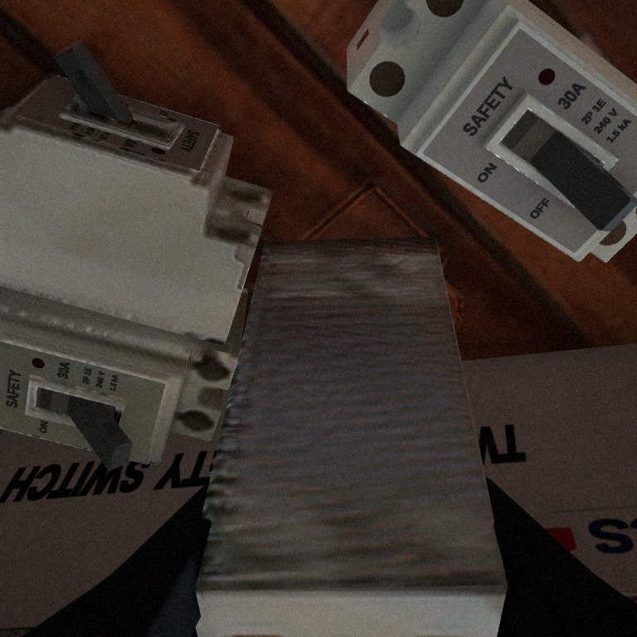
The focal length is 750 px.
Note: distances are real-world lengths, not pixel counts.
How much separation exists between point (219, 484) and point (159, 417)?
11.0 cm

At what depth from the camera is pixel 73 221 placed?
0.184 metres

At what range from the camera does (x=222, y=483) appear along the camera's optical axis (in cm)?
9.7

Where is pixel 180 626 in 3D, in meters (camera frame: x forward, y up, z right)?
(0.078, -0.032, -0.014)

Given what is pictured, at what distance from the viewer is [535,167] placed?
15.6cm

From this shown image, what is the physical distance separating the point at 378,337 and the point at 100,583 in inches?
2.36

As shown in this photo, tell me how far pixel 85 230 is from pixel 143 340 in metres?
0.034

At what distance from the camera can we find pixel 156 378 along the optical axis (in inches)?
7.64

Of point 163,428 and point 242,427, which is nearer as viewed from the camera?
point 242,427

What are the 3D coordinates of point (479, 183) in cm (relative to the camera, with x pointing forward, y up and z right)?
(16.0, 2.9, 3.4)

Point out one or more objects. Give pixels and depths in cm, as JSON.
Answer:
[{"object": "white breaker", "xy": [158, 246], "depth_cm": 18.7}, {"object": "circuit breaker", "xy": [370, 435], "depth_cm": 10.3}]

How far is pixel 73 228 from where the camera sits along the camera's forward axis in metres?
0.185

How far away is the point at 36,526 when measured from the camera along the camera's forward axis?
21.5 centimetres

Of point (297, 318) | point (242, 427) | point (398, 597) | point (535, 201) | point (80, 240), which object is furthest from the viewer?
point (80, 240)

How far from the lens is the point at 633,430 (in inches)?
8.35

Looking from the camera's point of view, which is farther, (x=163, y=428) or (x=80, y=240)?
(x=163, y=428)

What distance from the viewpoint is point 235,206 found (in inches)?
7.88

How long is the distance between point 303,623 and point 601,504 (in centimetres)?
13.0
